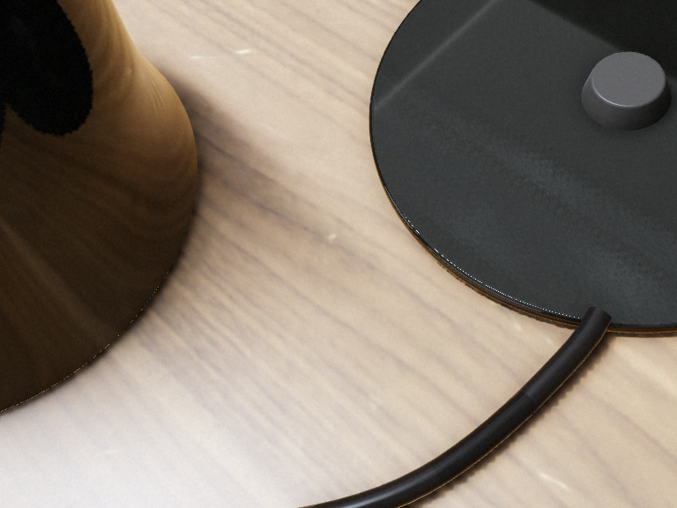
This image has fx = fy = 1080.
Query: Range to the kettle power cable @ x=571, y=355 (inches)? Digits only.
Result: 12.5
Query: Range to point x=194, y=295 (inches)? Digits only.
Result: 14.1
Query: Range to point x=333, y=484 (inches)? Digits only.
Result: 12.5
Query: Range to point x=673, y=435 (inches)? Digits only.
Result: 12.2
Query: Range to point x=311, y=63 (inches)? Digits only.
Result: 15.9
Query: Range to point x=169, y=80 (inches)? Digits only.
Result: 16.2
